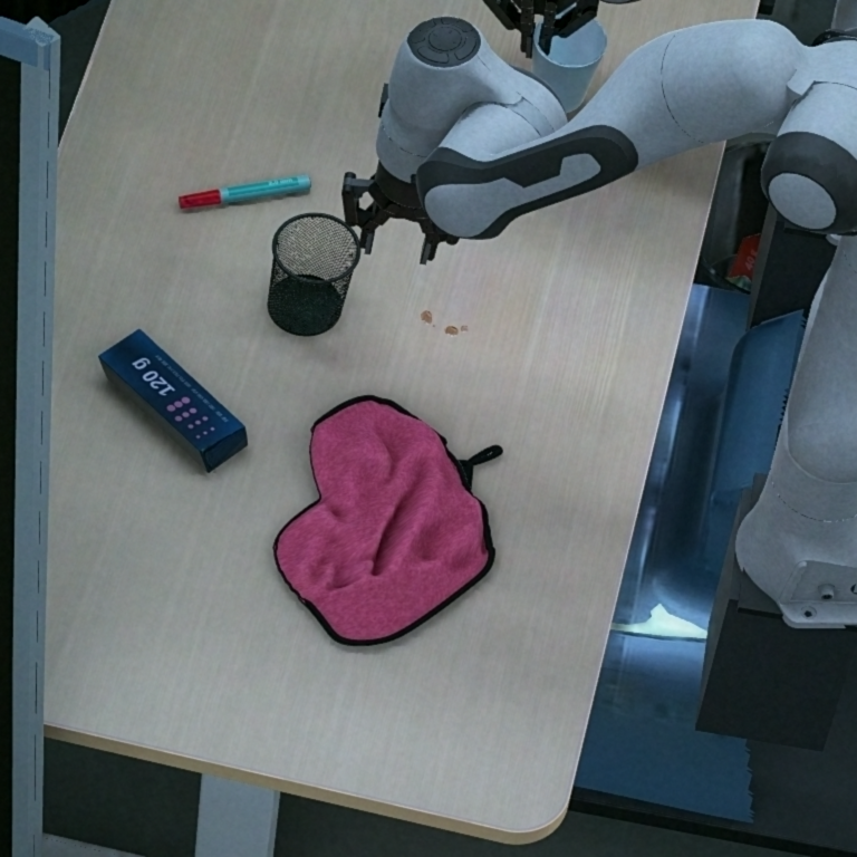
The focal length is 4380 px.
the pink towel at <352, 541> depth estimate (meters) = 4.5
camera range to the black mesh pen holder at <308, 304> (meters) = 4.7
